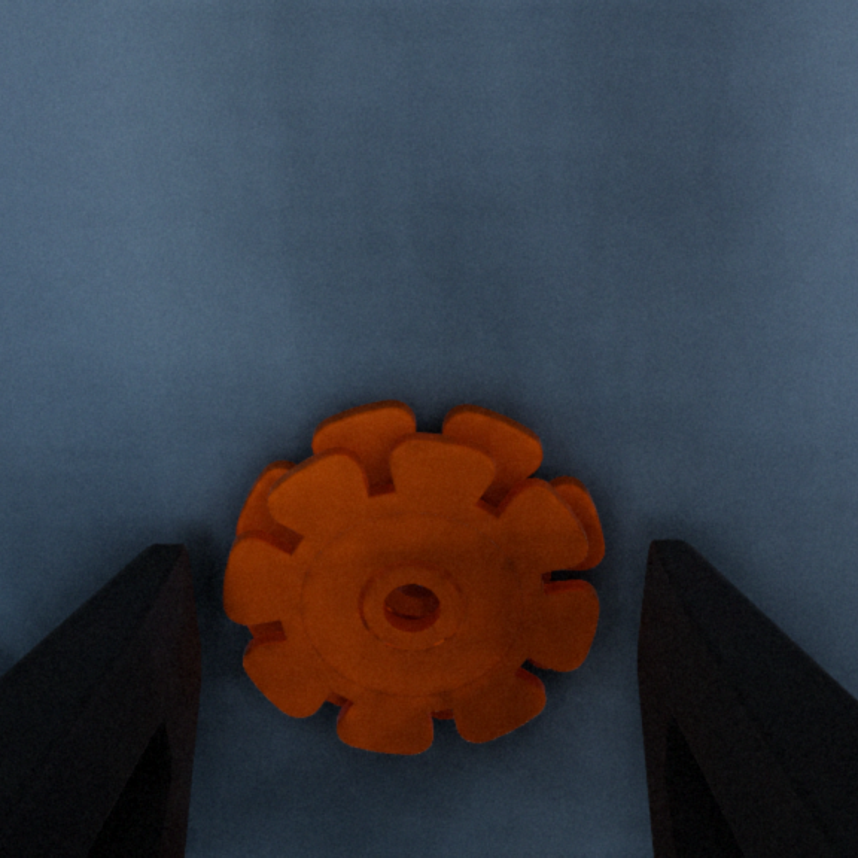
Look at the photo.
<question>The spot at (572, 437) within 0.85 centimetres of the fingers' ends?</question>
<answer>no</answer>
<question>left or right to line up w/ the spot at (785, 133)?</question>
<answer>It's right for the spot at (785, 133).</answer>
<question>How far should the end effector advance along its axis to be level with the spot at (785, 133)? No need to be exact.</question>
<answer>About 1 centimetre.</answer>
